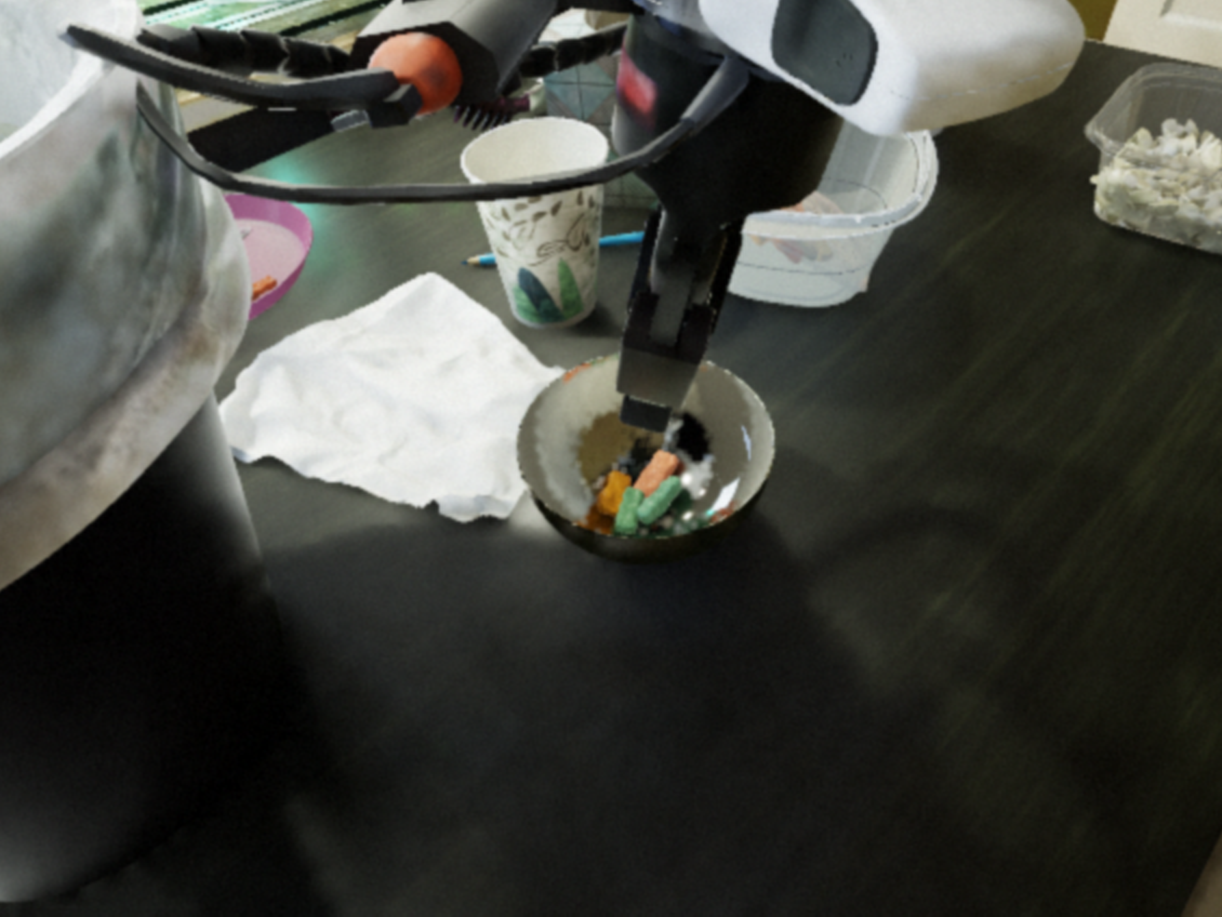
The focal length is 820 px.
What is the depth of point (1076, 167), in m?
0.640
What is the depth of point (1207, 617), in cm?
36.5
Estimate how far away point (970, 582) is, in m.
0.388
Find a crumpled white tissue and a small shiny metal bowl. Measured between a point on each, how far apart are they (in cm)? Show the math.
Crumpled white tissue: at (342, 394), depth ≈ 51.1 cm
Small shiny metal bowl: at (732, 446), depth ≈ 42.7 cm
Offset across the image ≈ 22.7 cm
Depth offset = 51.1 - 42.7 = 8.4 cm
Straight-line distance = sqrt(offset across the image^2 + depth offset^2) = sqrt(22.7^2 + 8.4^2) = 24.2 cm
